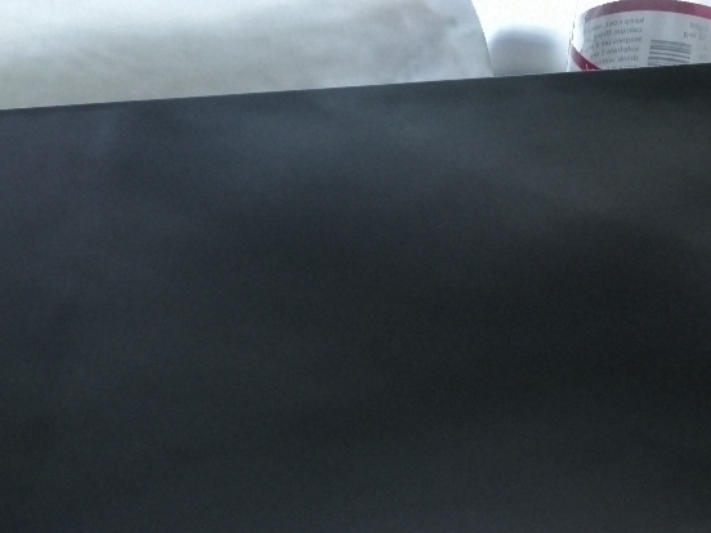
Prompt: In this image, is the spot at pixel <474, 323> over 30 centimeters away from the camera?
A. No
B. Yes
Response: B

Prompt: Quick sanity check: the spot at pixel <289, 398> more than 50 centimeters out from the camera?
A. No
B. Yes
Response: B

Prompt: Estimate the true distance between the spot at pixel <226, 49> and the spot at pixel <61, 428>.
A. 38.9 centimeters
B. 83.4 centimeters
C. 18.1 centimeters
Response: A

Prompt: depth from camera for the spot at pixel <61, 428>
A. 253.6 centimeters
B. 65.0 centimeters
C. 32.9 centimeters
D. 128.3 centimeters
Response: B

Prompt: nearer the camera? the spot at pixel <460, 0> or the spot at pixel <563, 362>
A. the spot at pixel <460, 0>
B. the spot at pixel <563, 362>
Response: B

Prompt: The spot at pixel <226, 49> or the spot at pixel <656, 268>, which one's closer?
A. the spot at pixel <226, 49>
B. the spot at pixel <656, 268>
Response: B

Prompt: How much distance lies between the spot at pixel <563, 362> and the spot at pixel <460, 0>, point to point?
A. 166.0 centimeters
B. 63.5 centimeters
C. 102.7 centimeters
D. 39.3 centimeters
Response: D

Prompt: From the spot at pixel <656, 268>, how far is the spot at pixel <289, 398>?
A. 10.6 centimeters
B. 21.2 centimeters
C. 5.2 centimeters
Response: A

